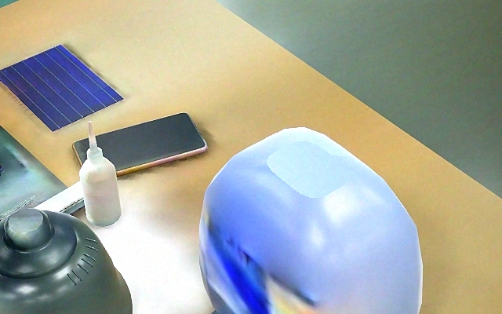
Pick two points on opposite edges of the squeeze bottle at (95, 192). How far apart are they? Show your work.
True size ≈ 4.2 cm
Opposite edges: (83, 194), (118, 189)
Size in pixels = √((118 − 83)² + (194 − 189)²) = 35 px
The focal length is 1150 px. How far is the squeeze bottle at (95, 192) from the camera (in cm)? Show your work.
Distance from the camera = focal length × true size / size in pixels = 1150 × 4.2 / 35 = 138.0 cm
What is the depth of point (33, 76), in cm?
162.4
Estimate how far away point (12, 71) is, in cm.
163.6
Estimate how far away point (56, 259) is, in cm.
116.3
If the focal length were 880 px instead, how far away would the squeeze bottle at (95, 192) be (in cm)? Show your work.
Distance from the camera = focal length × true size / size in pixels = 880 × 4.2 / 35 = 105.6 cm
